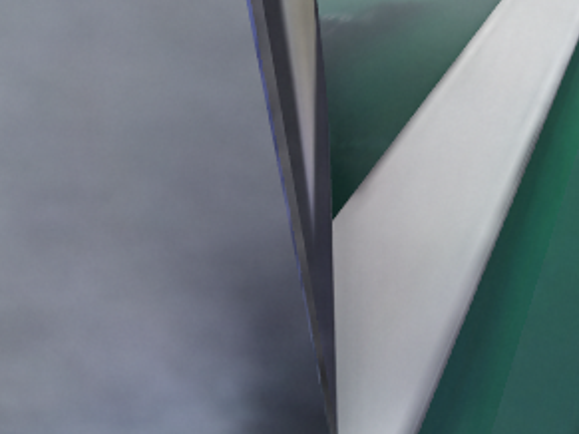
Which one is less deep in the scene, the point at (70, 214) or the point at (211, 425)? -> The point at (70, 214).
Am I right that the point at (530, 136) is closer to the camera than the point at (241, 289), or not? Yes or no? -> No.
For this image, determine the depth of the point at (546, 162). Report lengths in millimetres. -> 170 mm.
What's the distance to the point at (162, 367) from the camera position? Report lengths in millimetres. -> 83 mm.
distance from camera to the point at (56, 313)? Report lengths in millimetres. -> 74 mm.
